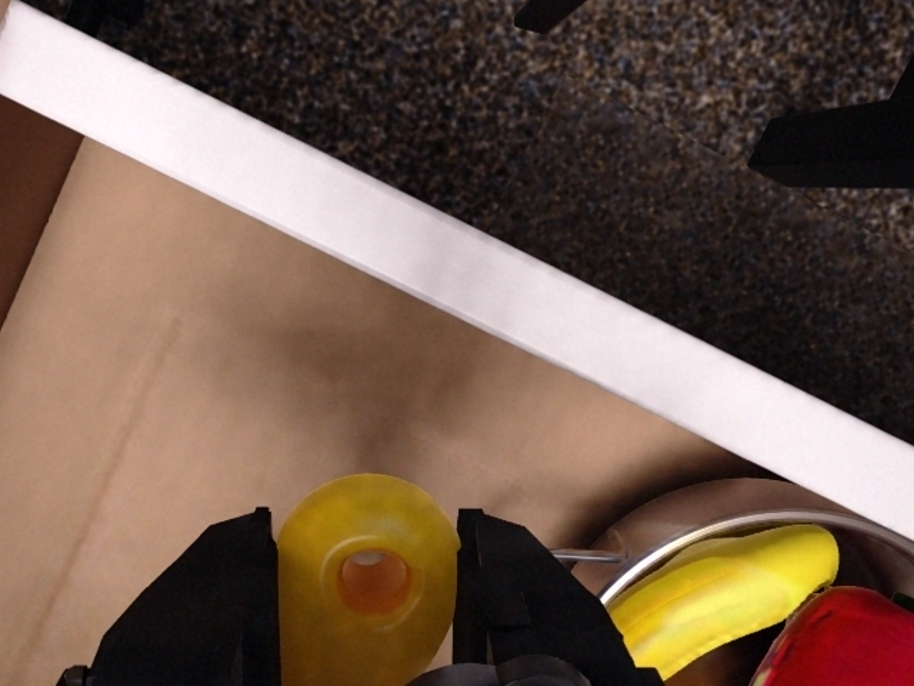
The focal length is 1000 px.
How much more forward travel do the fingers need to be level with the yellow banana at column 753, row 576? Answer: roughly 55 mm
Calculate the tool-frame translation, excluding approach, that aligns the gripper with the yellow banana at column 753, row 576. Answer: right by 79 mm, down by 23 mm
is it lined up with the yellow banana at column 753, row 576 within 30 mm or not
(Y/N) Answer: N
